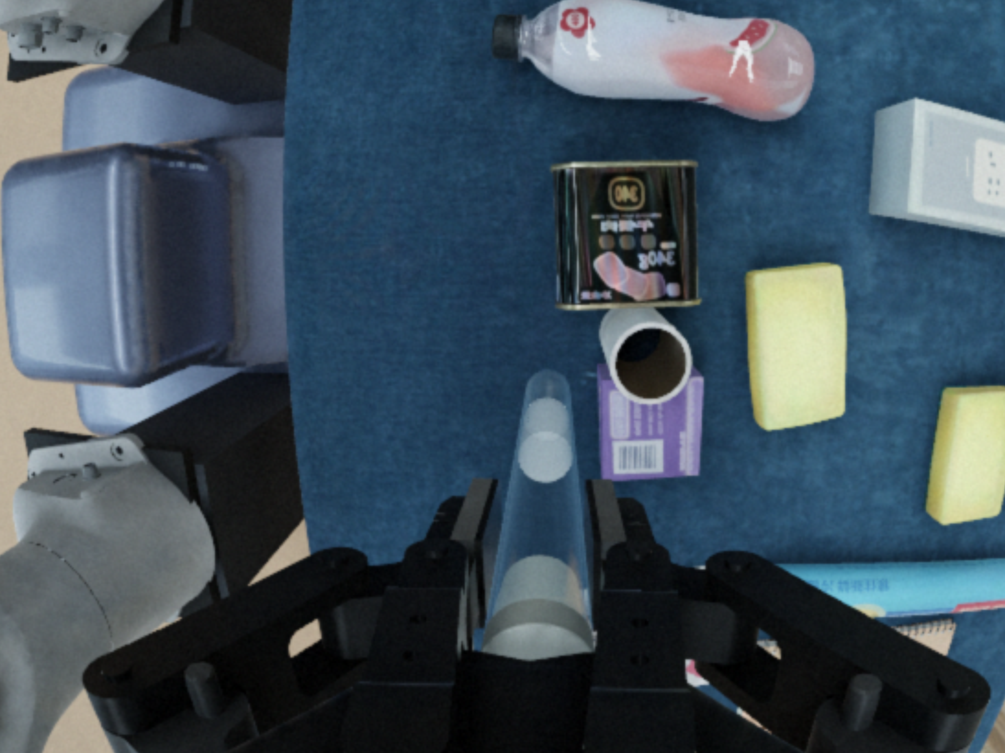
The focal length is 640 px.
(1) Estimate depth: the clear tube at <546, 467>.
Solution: about 17.4 centimetres
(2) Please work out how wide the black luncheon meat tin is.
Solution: about 9.0 centimetres
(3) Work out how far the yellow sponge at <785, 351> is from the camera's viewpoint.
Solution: about 41.6 centimetres
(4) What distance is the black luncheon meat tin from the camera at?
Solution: about 39.2 centimetres
